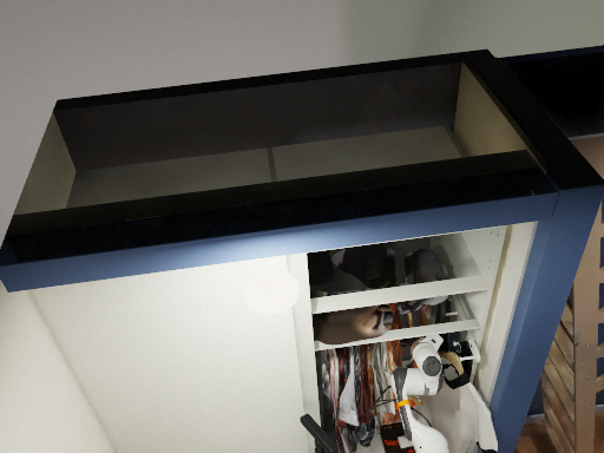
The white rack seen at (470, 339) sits 2.19 m from the camera.
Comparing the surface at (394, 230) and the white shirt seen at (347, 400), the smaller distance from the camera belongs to the surface at (394, 230).
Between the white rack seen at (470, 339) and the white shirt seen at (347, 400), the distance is 0.54 m.
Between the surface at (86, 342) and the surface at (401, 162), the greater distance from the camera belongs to the surface at (401, 162).
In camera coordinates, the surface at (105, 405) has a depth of 1.99 m.
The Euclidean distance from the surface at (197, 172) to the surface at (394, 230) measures 0.87 m.
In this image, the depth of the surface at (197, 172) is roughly 2.11 m.
